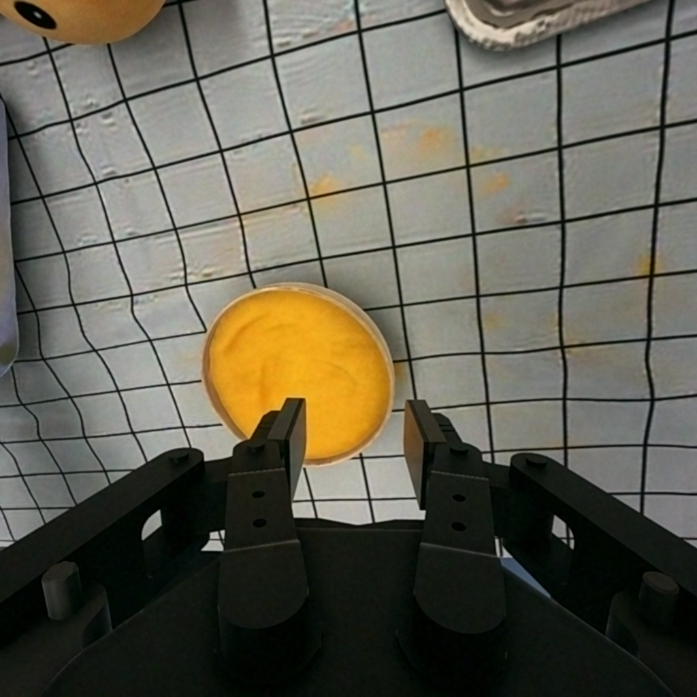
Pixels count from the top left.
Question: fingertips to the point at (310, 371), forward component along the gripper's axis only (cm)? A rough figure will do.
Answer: Roughly 10 cm.

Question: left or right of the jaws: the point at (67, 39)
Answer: Left.

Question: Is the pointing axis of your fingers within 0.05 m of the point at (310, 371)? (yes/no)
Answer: Yes.

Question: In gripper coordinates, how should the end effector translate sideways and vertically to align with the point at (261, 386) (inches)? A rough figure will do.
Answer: 2 in to the left and 1 in down.

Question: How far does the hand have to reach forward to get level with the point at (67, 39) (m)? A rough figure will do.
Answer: Roughly 0.08 m.

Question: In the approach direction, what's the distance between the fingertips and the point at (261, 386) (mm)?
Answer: Roughly 115 mm.

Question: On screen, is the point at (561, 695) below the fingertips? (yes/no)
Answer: Yes.

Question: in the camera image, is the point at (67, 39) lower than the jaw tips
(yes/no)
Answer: No.

